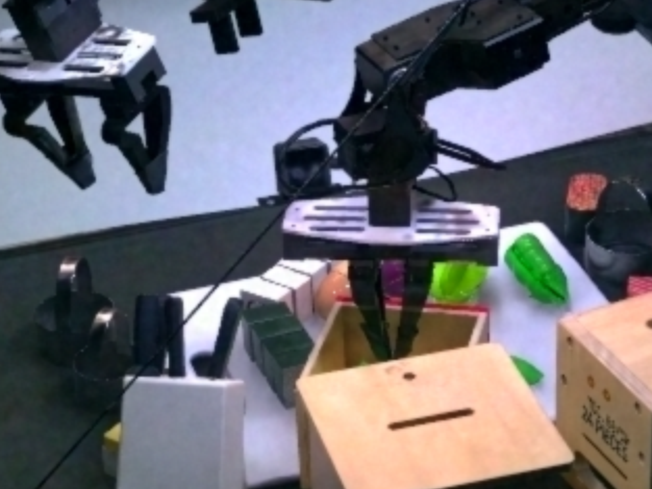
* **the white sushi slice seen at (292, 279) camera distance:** 1.74 m
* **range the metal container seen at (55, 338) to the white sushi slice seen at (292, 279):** 0.19 m
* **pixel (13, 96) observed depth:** 1.52 m
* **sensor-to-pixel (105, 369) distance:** 1.71 m
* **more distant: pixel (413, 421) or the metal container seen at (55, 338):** the metal container seen at (55, 338)
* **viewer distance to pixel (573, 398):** 1.53 m
